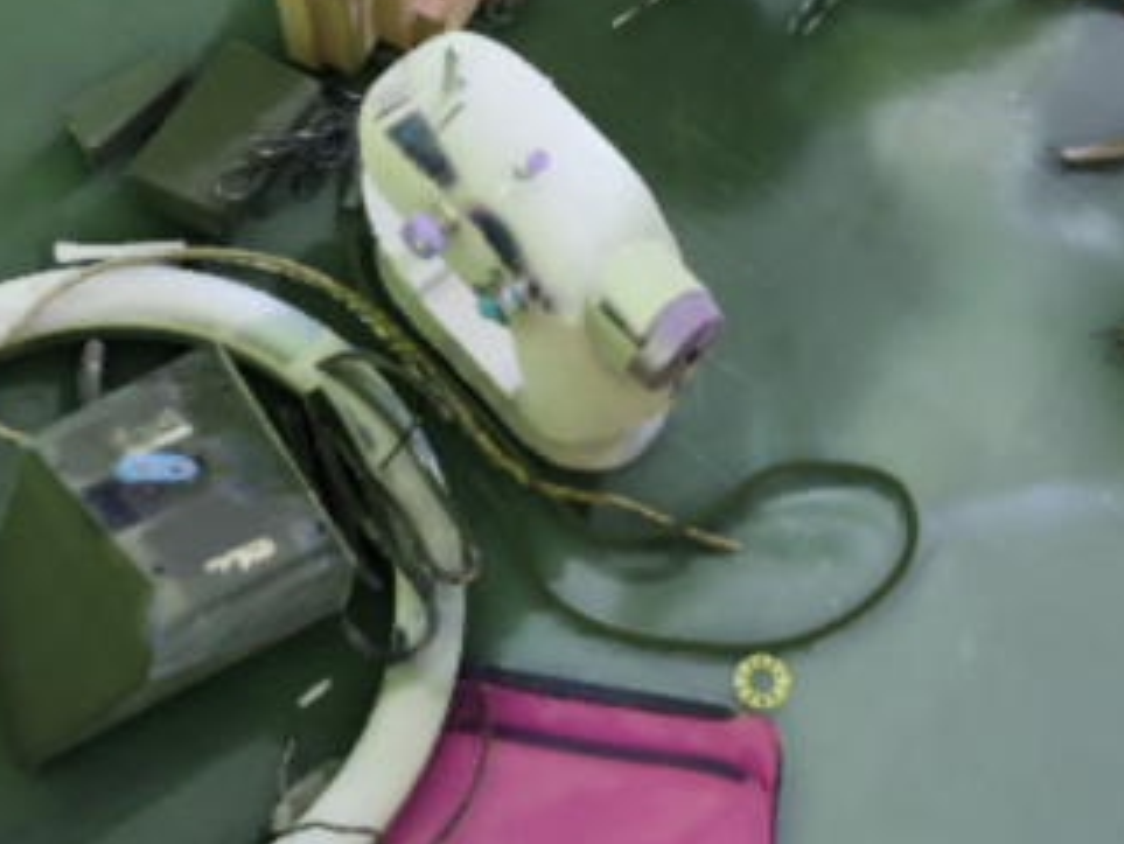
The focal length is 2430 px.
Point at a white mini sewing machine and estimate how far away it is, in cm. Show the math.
Position in the image: (554, 267)
Edge pixels: (375, 87), (669, 406)
Size in pixels = √((669 − 375)² + (406 − 87)²) = 434 px
True size ≈ 16.9 cm
Distance = focal length × true size / size in pixels = 2430 × 16.9 / 434 = 94.6 cm
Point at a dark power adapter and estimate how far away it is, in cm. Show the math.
Position in the image: (236, 110)
Edge pixels: (169, 216), (284, 66)
Size in pixels = √((284 − 169)² + (216 − 66)²) = 189 px
True size ≈ 8.3 cm
Distance = focal length × true size / size in pixels = 2430 × 8.3 / 189 = 106.7 cm
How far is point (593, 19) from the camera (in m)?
1.12
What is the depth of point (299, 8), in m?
1.05
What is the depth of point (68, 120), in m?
1.09
